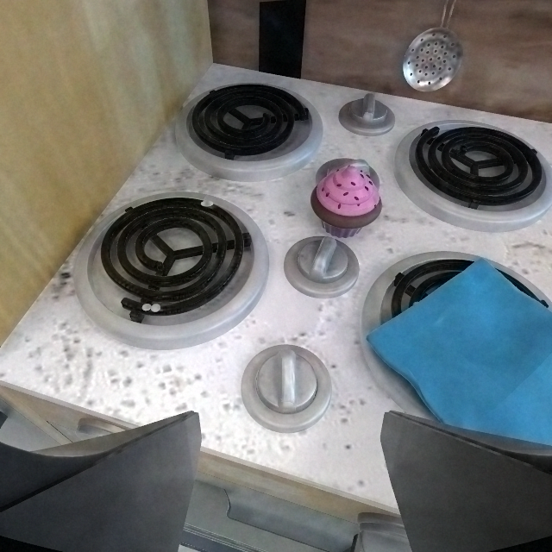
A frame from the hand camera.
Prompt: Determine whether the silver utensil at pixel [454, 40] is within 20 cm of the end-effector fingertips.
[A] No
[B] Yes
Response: [A] No

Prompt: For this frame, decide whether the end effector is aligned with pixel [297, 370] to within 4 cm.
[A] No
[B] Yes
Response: [A] No

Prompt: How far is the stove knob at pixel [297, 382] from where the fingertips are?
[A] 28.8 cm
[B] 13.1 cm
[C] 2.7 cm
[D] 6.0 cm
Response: [B] 13.1 cm

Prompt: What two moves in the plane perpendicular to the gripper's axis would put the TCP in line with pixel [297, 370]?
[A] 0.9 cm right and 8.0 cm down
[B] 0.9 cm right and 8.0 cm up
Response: [A] 0.9 cm right and 8.0 cm down

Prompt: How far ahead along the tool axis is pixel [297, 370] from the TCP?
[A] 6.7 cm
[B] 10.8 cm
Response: [B] 10.8 cm

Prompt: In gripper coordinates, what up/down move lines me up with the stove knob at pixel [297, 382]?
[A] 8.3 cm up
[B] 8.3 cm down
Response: [B] 8.3 cm down

